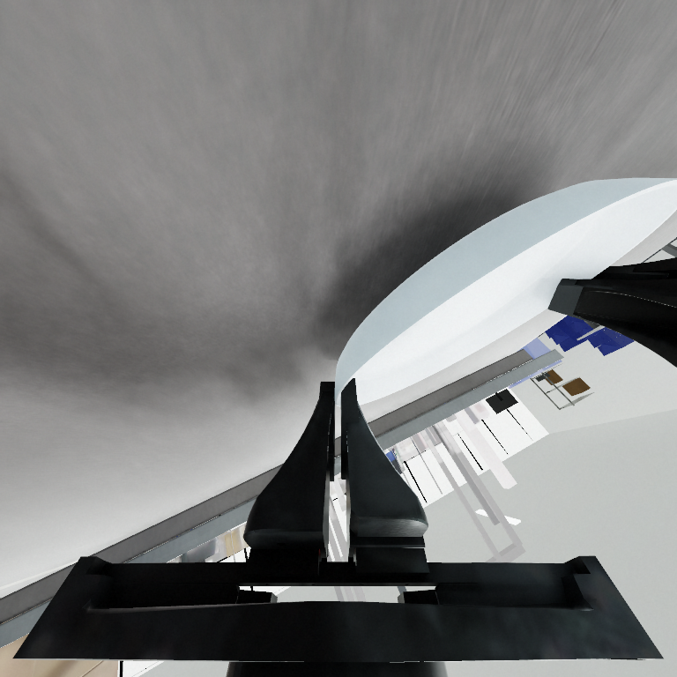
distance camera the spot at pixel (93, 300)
~8.6 centimeters
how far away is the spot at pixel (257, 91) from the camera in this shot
~6.1 centimeters
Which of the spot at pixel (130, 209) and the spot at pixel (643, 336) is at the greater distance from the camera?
The spot at pixel (643, 336)
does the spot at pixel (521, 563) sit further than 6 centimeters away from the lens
Yes
